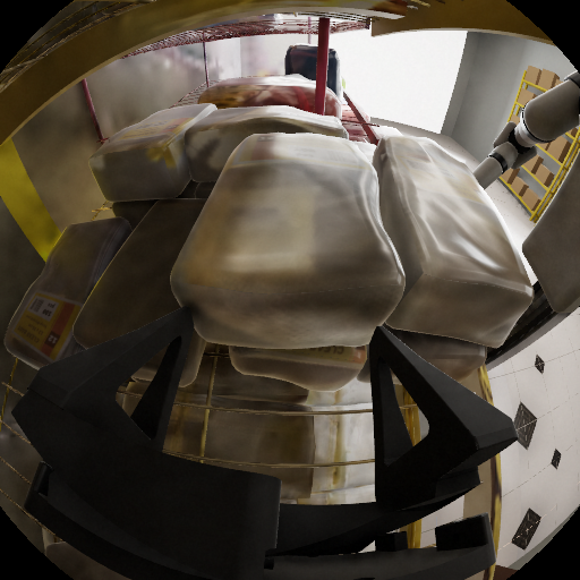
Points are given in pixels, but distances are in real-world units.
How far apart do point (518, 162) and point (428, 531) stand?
142.8 cm

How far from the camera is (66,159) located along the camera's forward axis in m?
0.31

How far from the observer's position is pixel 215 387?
0.26 meters

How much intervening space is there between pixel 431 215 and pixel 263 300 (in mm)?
118

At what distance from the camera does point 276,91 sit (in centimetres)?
37.8

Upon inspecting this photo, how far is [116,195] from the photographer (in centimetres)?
23.2

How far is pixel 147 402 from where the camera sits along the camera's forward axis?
87mm

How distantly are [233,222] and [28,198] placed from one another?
1.256ft

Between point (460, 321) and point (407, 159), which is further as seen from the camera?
point (407, 159)

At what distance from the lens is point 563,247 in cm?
23.2

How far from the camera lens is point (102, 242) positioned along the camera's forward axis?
20.5 centimetres

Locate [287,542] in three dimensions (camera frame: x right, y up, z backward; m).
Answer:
(-0.001, -0.080, -0.050)

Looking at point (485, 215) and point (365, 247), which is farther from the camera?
point (485, 215)

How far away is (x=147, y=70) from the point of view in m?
0.47

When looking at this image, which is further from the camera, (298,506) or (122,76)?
(122,76)

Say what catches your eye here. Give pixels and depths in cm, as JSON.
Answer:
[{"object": "pack", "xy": [139, 170], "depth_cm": 20.7}, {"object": "red rack", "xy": [324, 36], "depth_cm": 23.7}]

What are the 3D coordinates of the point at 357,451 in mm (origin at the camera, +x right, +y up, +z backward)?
(88, -211, -271)

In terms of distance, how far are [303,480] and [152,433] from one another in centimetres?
19.9
